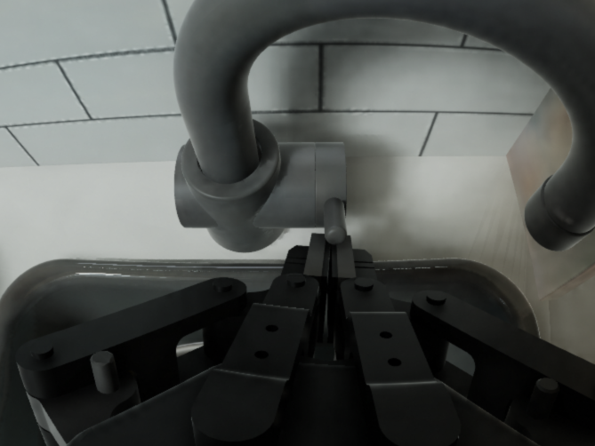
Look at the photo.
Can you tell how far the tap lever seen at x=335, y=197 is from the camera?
156 mm

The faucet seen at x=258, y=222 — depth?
164 mm

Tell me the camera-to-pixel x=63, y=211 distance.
200 mm

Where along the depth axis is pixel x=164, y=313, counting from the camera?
98 mm

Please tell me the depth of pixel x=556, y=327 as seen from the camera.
169 mm

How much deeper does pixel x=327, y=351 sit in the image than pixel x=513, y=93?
63 mm

